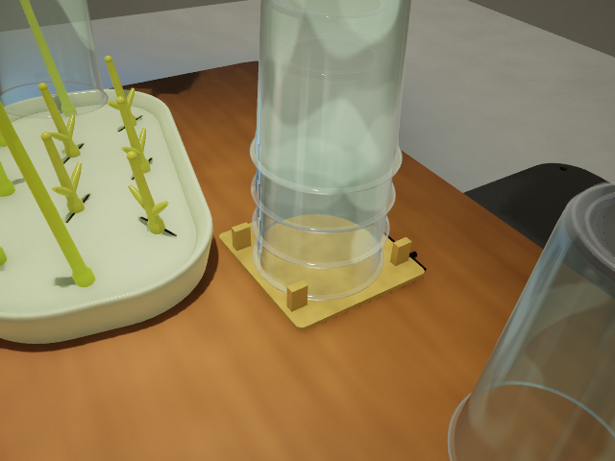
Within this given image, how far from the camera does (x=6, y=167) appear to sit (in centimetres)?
42.9

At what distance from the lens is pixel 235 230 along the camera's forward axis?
0.377 m

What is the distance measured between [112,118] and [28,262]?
0.199 m

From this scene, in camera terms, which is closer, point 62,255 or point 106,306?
point 106,306

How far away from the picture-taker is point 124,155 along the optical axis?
1.468 ft

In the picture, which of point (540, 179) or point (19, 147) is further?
point (540, 179)

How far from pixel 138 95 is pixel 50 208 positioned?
0.864 feet

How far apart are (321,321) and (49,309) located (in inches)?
6.45

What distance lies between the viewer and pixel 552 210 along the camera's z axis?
2.874 ft

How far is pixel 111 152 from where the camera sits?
450mm

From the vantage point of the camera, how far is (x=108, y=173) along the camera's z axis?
0.425 m

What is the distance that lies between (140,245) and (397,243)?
0.175m

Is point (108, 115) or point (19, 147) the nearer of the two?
point (19, 147)

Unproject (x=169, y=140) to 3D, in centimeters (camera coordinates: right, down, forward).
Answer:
(-12.1, -7.9, 46.8)

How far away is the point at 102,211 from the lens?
0.386 metres

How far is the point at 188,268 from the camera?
1.100 ft

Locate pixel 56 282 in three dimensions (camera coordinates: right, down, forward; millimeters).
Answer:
(-156, 32, 330)
